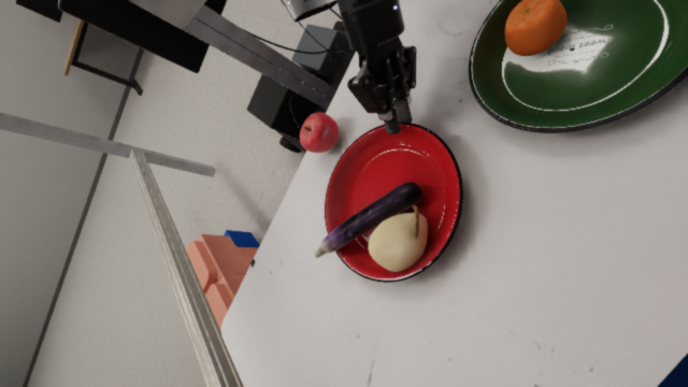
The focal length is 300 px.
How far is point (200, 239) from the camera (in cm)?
144.4
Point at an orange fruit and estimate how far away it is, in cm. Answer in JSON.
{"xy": [526, 17], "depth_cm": 35.4}
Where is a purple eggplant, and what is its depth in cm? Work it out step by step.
Pixel: (355, 228)
Opposite edges: (315, 254), (420, 186)
Size in pixels = √((420 − 315)² + (254 − 186)²) = 125 px
True size ≈ 20.1 cm
Depth = focal length × true size ÷ size in pixels = 300 × 20.1 ÷ 125 = 48.2 cm
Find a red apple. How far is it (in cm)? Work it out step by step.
Pixel: (315, 140)
Opposite edges: (300, 132), (339, 132)
Size in pixels = 339 − 300 = 39 px
True size ≈ 7.5 cm
Depth = focal length × true size ÷ size in pixels = 300 × 7.5 ÷ 39 = 57.7 cm
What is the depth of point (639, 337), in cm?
28.9
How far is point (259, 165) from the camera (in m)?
1.779
